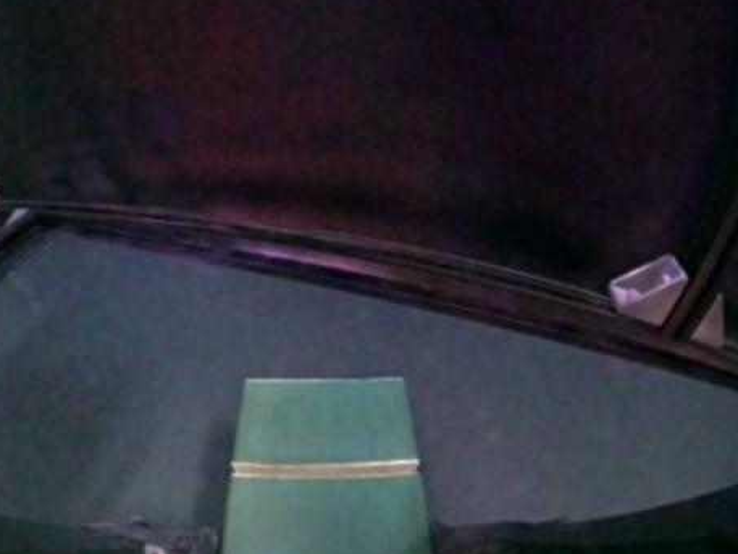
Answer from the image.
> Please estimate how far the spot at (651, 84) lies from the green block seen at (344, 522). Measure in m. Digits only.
0.173
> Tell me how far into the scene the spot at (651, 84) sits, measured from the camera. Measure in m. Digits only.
0.098
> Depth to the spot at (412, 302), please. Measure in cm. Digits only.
15.7
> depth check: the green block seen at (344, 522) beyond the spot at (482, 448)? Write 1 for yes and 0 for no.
0
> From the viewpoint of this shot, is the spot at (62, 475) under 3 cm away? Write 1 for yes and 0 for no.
0
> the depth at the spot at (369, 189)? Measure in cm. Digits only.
16.0
